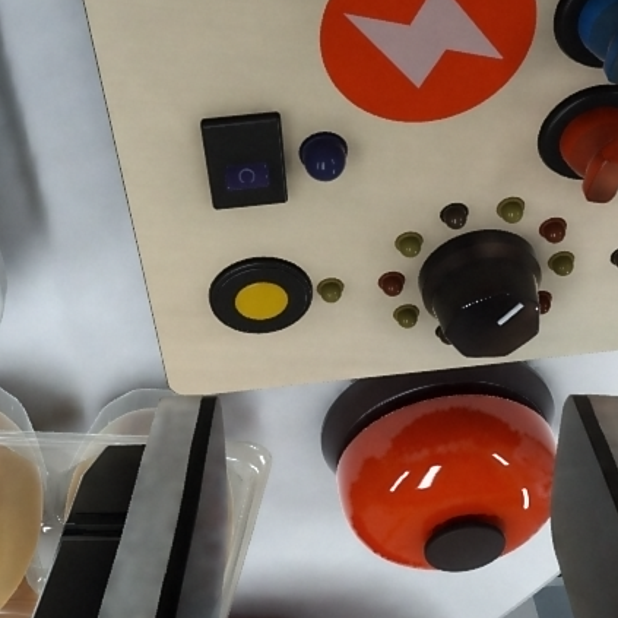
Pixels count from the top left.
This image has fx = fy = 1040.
Operator: Depth to the spot at pixel (48, 187), please. In inches, please. Number only.
Robot: 9.5
Operator: Depth to the spot at pixel (181, 563), please. In inches, please. Number only.
Robot: 3.7
Operator: Depth to the spot at pixel (458, 418), please. In inches, please. Number only.
Robot: 11.1
Operator: Depth to the spot at pixel (247, 330), please. In inches, please. Number only.
Robot: 9.4
Operator: Depth to the spot at pixel (433, 154), please. In inches, please. Number only.
Robot: 8.2
